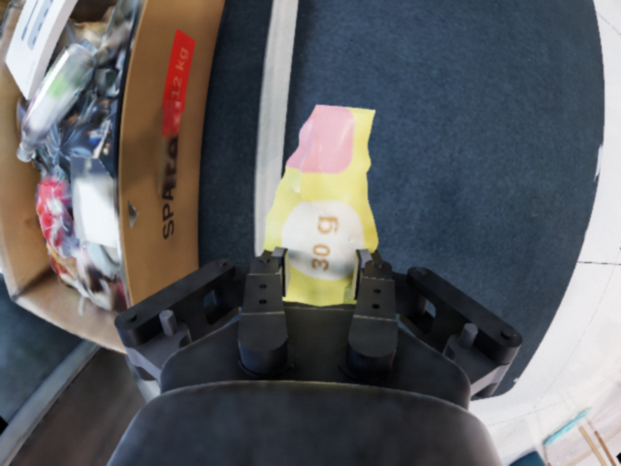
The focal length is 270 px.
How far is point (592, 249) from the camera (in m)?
0.381
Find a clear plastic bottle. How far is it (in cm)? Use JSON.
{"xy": [56, 80], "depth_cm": 17.9}
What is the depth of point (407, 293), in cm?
10.7
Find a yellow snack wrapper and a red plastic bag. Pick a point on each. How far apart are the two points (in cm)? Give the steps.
Yellow snack wrapper: at (312, 219), depth ≈ 12.8 cm
Red plastic bag: at (51, 205), depth ≈ 25.9 cm
Gap across the image ≈ 37.1 cm
Depth gap = 25.9 − 12.8 = 13.1 cm
Total distance = √(gap across the image² + depth gap²) = √(37.1² + 13.1²) = 39.3 cm
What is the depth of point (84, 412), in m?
0.323
